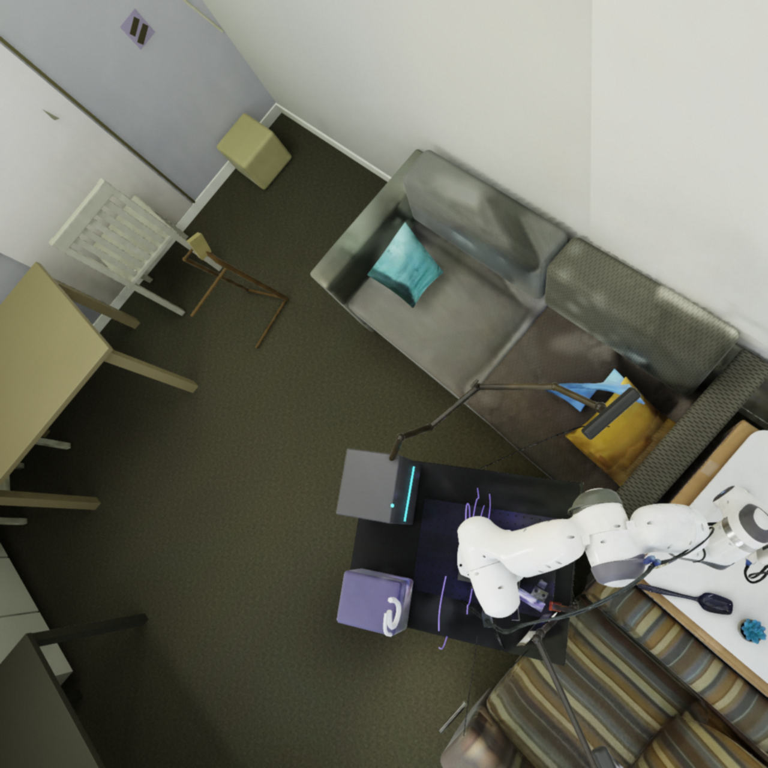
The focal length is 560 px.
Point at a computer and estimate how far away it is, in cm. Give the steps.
Location: (368, 485)
Endpoints: (374, 520), (383, 453)
Span in the image = sqrt((383 - 374)**2 + (520 - 453)**2) = 68 px
Actual span ~ 21.1 cm
Distance from the camera = focal length * actual span / span in the image = 560 * 21.1 / 68 = 173.8 cm
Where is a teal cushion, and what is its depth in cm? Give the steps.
Location: (414, 263)
Endpoints: (386, 248), (432, 281)
Span in the image = sqrt((432 - 386)**2 + (281 - 248)**2) = 57 px
Actual span ~ 23.8 cm
Distance from the camera = focal length * actual span / span in the image = 560 * 23.8 / 57 = 233.8 cm
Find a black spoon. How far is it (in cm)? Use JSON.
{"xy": [710, 602], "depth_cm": 165.1}
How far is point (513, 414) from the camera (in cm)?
221.9
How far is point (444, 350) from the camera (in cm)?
237.5
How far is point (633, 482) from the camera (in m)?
1.85
